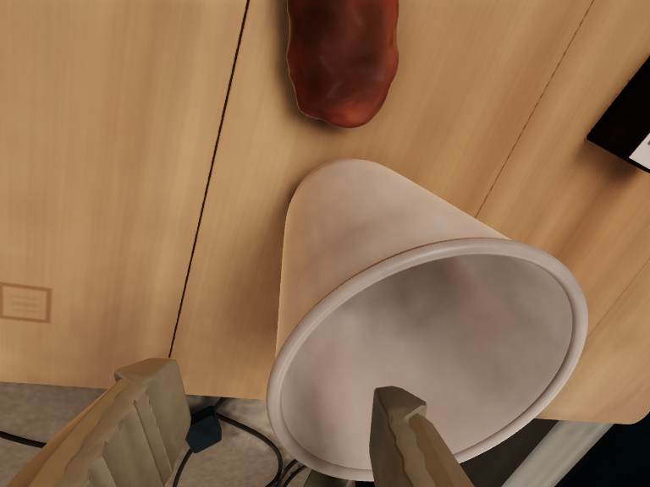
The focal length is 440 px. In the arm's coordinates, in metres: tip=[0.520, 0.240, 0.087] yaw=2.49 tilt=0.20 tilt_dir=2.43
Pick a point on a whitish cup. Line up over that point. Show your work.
Whitish cup: pixel (414, 303)
Going straight down, the gripper lands at: (282, 383)
Offset right in the picture ≈ 0.071 m
Offset up in the picture ≈ -0.032 m, after correcting for the viewing angle (in raw pixels, the point is above the landing spot)
Picture right, in the arm's axes = (cos(yaw), sin(yaw)) = (cos(2.49), sin(2.49)) = (-0.795, 0.606)
Picture up, in the arm's axes = (-sin(yaw), cos(yaw)) = (-0.606, -0.795)
Move = offset right × picture right + offset up × picture up = 0.071 × (-0.795, 0.606) + (-0.032) × (-0.606, -0.795) = (-0.037, 0.068) m
New position = tip + move = (0.520, 0.240) + (-0.037, 0.068) = (0.483, 0.308) m
Length of the move = √((-0.037)² + 0.068²) = 0.077 m
Lined up before the move (within 0.02 m)? 0.077 ≥ 0.02, so no
